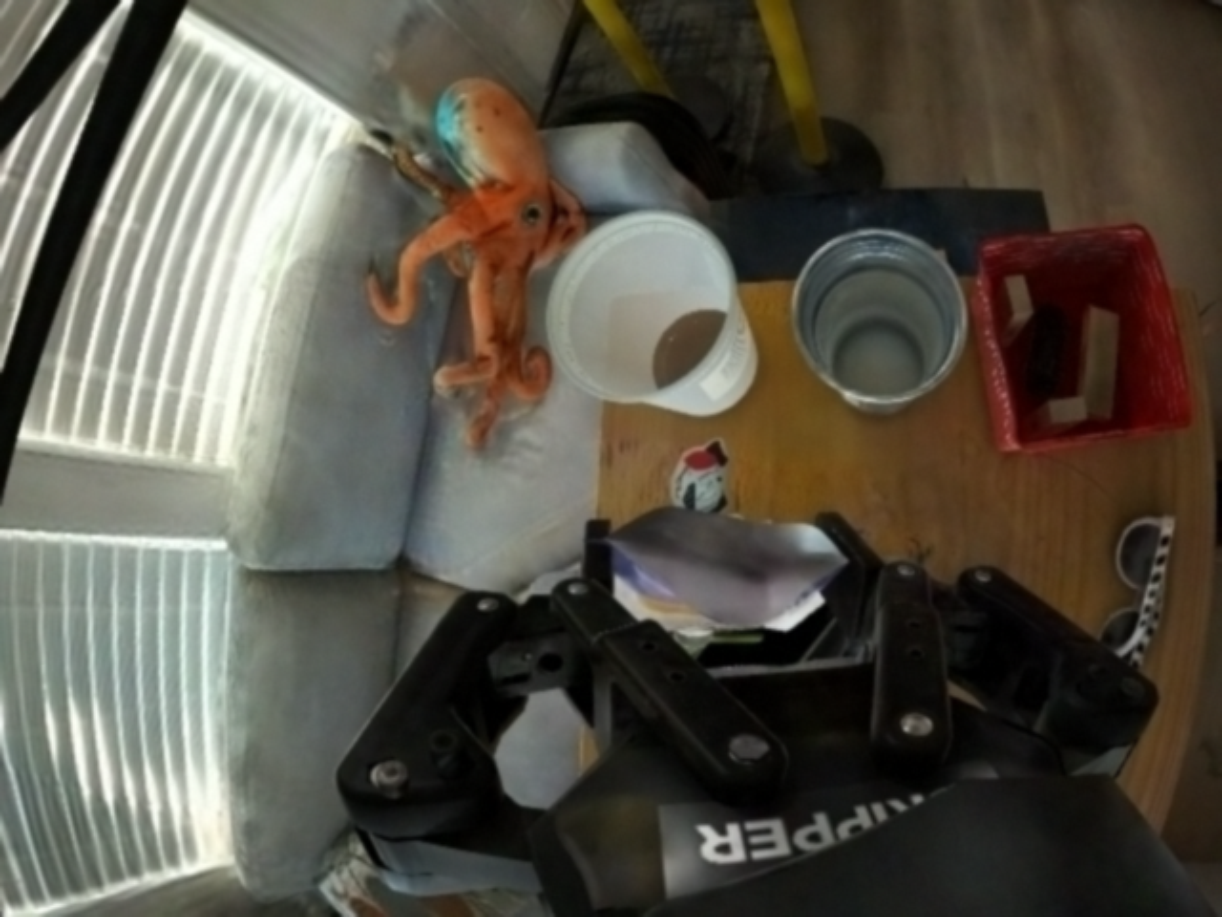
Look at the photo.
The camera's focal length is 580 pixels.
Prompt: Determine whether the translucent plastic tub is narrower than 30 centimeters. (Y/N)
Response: Y

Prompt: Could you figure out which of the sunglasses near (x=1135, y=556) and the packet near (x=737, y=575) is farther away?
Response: sunglasses

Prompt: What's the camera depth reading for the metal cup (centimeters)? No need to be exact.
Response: 40

